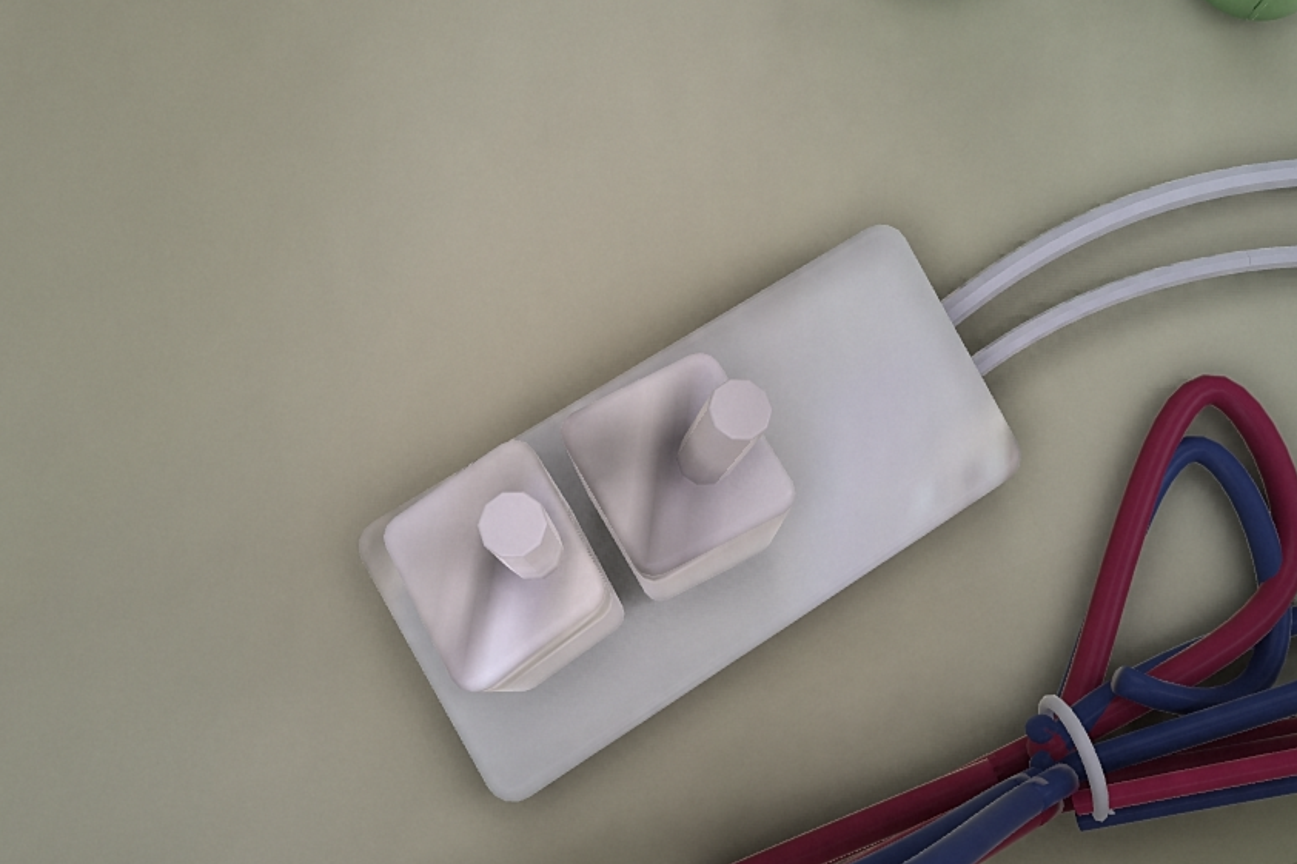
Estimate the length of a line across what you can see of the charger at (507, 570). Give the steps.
True span ≈ 2.3 cm
Edge pixels: (420, 617), (582, 531)
Span in the image = sqrt((582 - 420)^2 + (617 - 531)^2) = 183 px
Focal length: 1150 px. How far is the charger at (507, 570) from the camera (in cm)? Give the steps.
Distance from the camera = focal length * true span / span in the image = 1150 * 2.3 / 183 = 14.5 cm
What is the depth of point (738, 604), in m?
0.20
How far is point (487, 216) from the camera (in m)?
0.23
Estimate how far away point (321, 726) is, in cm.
21.4
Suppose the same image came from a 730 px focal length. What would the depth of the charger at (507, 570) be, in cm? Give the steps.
Distance from the camera = focal length * true span / span in the image = 730 * 2.3 / 183 = 9.2 cm
